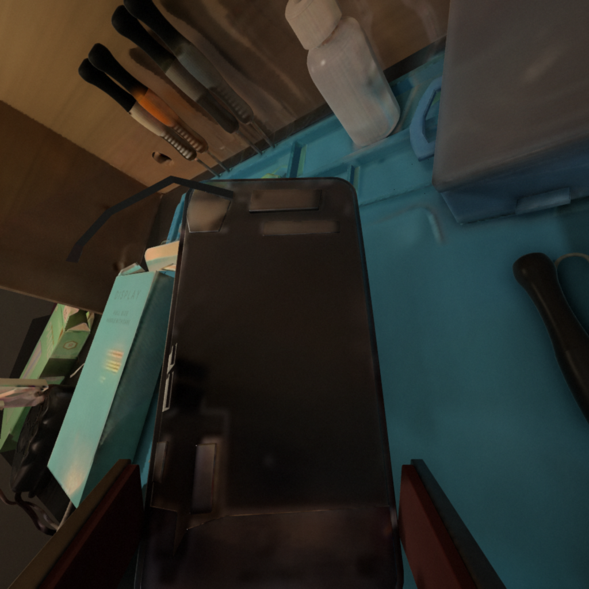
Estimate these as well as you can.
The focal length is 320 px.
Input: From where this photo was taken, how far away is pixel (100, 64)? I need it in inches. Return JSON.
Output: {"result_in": 9.3}
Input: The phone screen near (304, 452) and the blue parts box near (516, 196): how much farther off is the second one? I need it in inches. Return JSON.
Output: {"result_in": 1.4}
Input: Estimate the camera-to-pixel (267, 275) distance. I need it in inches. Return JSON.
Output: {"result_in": 5.0}
